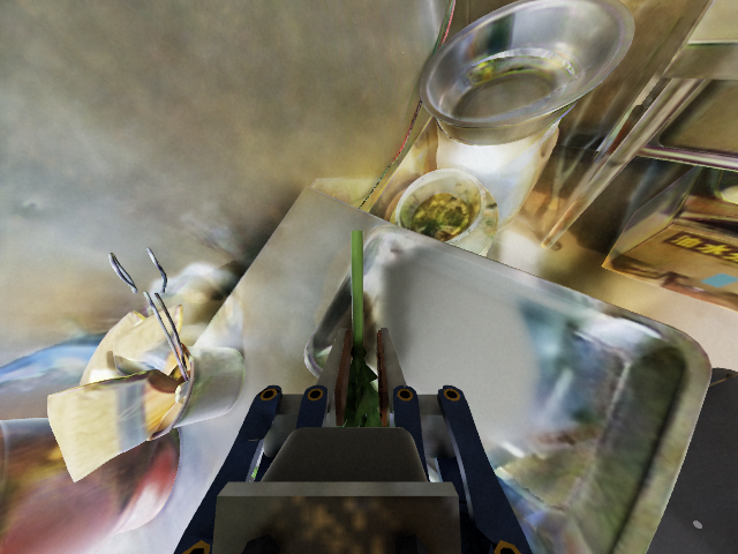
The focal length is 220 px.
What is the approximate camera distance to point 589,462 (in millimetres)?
188

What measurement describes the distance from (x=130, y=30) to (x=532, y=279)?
59.5cm

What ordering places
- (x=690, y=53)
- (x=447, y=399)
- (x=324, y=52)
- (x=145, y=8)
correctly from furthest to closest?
(x=324, y=52) → (x=690, y=53) → (x=145, y=8) → (x=447, y=399)

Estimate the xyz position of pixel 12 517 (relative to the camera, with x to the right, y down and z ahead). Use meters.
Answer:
(-0.418, 0.282, 0.255)

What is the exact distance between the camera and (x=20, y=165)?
28.3 cm

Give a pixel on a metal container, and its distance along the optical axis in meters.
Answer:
(211, 379), 0.378 meters

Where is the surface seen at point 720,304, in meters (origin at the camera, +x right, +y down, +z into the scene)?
(1.214, 0.094, 0.753)

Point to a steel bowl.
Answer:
(543, 95)

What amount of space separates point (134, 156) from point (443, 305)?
529 mm

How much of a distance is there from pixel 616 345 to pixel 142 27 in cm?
68.8

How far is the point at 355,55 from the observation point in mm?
535

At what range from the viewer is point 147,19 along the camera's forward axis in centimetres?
30.1

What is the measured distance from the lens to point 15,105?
263mm

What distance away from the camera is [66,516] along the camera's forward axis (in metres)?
0.29

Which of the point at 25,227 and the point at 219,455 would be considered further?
the point at 219,455

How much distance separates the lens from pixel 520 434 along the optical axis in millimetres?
210

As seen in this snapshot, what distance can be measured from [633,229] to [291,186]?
126.2 cm

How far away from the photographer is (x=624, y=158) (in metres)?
0.53

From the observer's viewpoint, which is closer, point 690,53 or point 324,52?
point 690,53
